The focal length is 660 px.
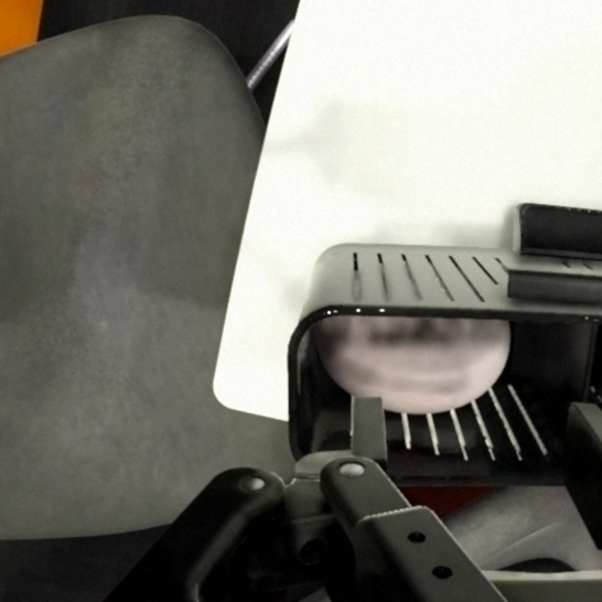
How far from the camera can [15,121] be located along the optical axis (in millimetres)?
560

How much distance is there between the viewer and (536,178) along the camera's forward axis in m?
0.29

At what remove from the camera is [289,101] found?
0.29m

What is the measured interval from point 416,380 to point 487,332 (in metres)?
0.03

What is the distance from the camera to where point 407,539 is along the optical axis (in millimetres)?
90

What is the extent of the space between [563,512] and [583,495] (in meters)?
0.44

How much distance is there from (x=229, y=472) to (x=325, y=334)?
126mm

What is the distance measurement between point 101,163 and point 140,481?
1.011 ft

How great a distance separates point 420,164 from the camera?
11.50 inches

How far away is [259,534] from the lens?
0.11 m

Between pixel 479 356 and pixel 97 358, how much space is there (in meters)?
0.46

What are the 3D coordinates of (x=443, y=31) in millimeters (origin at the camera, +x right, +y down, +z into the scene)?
(61, -123, 277)

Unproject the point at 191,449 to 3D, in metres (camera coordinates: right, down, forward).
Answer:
(-0.107, 0.141, 0.623)

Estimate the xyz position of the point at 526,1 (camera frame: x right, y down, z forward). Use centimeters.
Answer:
(9.7, -14.0, 27.0)

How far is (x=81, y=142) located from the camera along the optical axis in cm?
55.8

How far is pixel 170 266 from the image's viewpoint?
1.893ft

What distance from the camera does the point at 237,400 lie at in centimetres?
32.5
